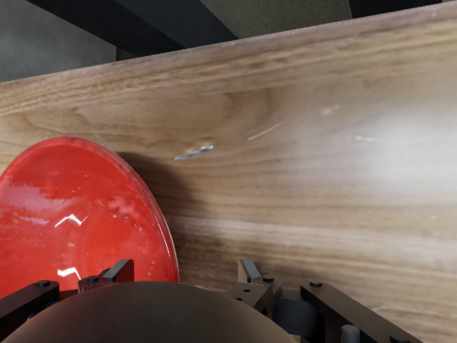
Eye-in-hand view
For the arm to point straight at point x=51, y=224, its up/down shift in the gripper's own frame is two centimetres up.
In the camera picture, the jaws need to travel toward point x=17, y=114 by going up.
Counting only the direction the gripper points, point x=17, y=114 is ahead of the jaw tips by twelve centimetres.
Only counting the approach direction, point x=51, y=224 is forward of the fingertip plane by seven centimetres.
